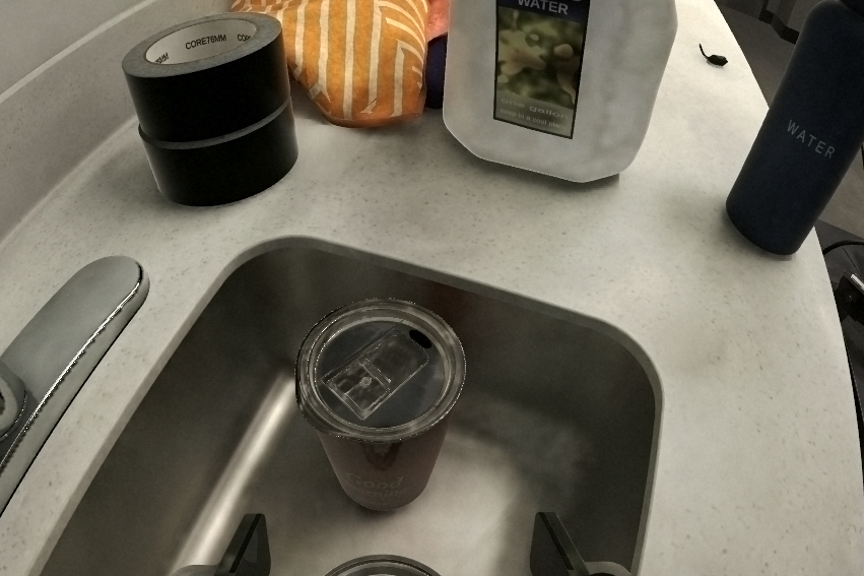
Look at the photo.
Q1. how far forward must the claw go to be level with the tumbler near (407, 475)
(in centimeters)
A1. 13.0 cm

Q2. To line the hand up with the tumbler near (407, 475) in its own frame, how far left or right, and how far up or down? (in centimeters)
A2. 0.6 cm to the right and 4.5 cm down

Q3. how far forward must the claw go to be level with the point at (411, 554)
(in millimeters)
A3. 165 mm

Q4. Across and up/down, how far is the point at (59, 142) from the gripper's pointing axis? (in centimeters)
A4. 27.9 cm to the left and 18.6 cm up

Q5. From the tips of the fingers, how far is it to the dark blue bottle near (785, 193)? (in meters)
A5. 0.335 m

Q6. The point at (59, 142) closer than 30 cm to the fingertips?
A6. No

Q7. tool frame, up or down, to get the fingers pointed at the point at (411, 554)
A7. Down

